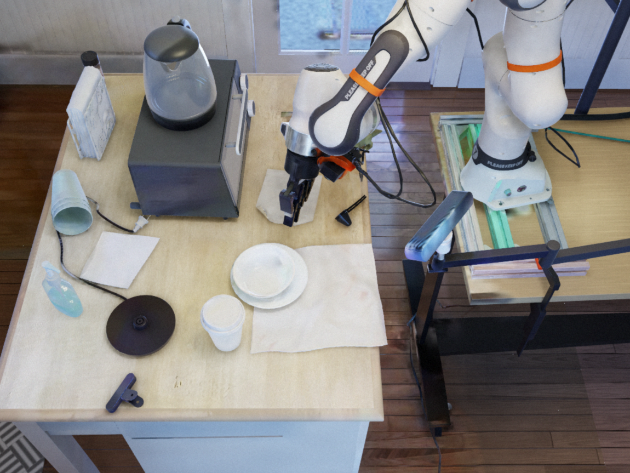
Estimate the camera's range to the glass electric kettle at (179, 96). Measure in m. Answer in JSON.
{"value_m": 1.49}

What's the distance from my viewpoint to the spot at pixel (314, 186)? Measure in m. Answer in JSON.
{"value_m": 1.75}

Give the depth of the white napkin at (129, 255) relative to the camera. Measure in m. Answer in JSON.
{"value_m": 1.61}

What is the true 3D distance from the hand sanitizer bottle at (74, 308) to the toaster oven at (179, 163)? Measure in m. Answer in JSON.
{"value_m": 0.38}

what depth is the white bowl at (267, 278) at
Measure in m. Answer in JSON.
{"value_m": 1.58}

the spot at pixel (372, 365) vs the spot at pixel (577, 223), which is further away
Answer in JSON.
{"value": "spot at pixel (577, 223)"}

